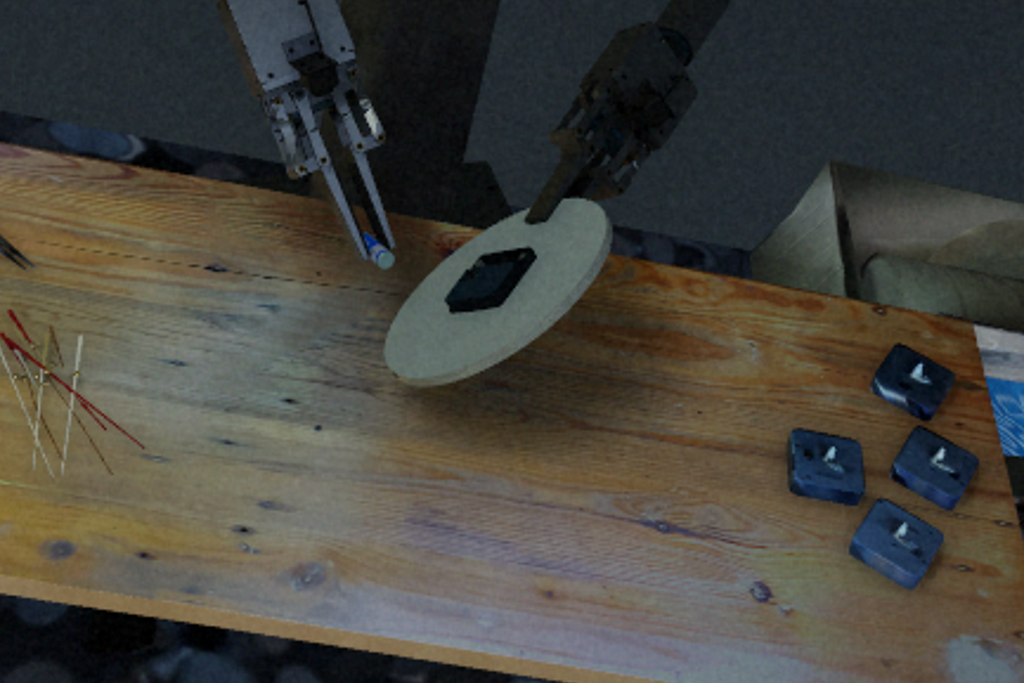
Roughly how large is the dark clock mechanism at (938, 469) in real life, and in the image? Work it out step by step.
Physical size ≈ 6.1 cm
Opposite edges: (901, 448), (966, 486)
Apparent size = √((966 − 901)² + (486 − 448)²) = 75 px
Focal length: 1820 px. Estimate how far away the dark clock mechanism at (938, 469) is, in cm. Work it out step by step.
Distance = focal length × physical size ÷ apparent size = 1820 × 6.1 ÷ 75 = 148.0 cm
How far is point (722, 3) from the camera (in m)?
1.66
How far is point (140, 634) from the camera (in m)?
2.19
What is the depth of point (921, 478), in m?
1.51
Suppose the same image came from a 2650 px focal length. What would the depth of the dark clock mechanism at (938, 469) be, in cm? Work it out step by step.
Distance = focal length × physical size ÷ apparent size = 2650 × 6.1 ÷ 75 = 215.5 cm
